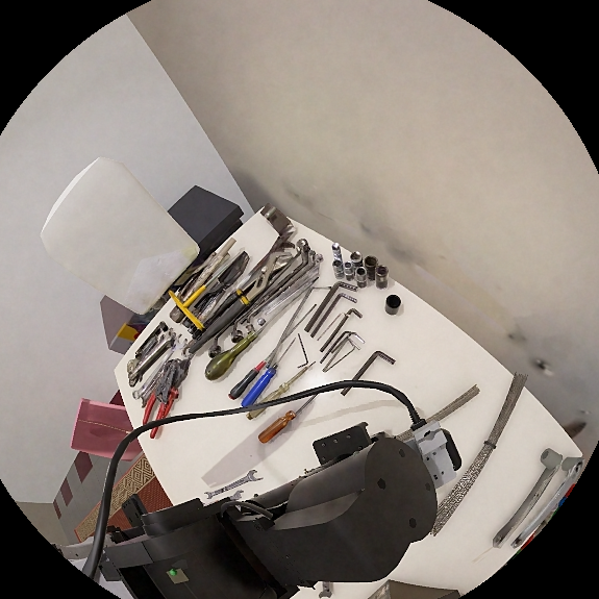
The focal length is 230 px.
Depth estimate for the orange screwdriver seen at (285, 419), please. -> The camera sees the orange screwdriver seen at (285, 419) at a depth of 0.302 m.
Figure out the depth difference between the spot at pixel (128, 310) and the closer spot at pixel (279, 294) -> In this image, the spot at pixel (128, 310) is behind the spot at pixel (279, 294) by roughly 0.136 m.
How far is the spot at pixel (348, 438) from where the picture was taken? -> Seen from the camera, the spot at pixel (348, 438) lies at a depth of 0.181 m.
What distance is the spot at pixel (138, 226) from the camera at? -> The spot at pixel (138, 226) is at a depth of 0.336 m.
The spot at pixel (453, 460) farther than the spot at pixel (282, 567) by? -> Subtracting the depth of the spot at pixel (282, 567) from that of the spot at pixel (453, 460) gives 0.068 m.
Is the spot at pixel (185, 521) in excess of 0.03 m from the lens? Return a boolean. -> true
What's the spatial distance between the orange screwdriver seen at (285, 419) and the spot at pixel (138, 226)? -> The vector from the orange screwdriver seen at (285, 419) to the spot at pixel (138, 226) has a length of 0.413 m.
